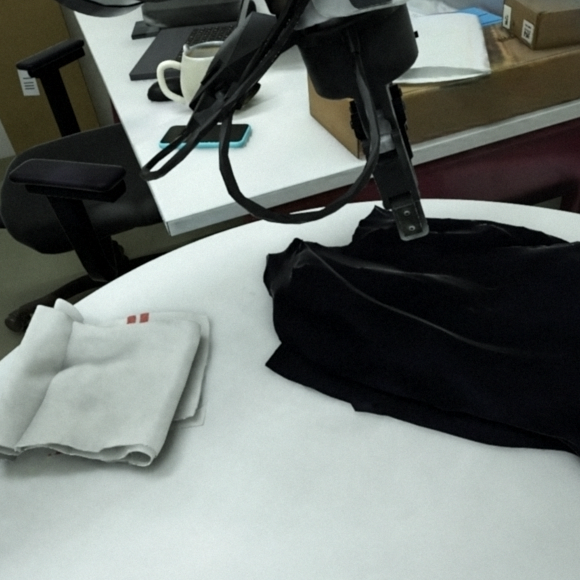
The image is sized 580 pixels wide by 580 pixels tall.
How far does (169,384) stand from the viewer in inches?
18.95

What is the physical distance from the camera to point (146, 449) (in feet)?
1.42

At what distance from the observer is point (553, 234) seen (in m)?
0.63

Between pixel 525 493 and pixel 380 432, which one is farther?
pixel 380 432

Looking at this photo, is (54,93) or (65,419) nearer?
(65,419)

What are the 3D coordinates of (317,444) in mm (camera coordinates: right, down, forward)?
(22, 125, 450)

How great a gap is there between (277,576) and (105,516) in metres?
0.14

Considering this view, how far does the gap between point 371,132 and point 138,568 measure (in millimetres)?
331

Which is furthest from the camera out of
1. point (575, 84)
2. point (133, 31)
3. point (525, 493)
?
point (133, 31)

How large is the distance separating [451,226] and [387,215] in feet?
0.24

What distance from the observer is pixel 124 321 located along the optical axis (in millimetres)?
572

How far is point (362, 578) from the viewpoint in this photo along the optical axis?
0.37 meters

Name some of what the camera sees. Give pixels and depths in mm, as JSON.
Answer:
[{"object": "white towel", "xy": [118, 363], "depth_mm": 516}, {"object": "small brown cardboard box", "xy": [558, 19], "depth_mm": 810}]

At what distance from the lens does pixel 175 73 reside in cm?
113.2

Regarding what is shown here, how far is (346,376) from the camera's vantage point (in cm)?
48.8

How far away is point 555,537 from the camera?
0.38m

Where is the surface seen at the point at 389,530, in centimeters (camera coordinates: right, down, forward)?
(7.0, 17.0, 39.2)

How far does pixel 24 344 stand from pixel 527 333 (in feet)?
1.46
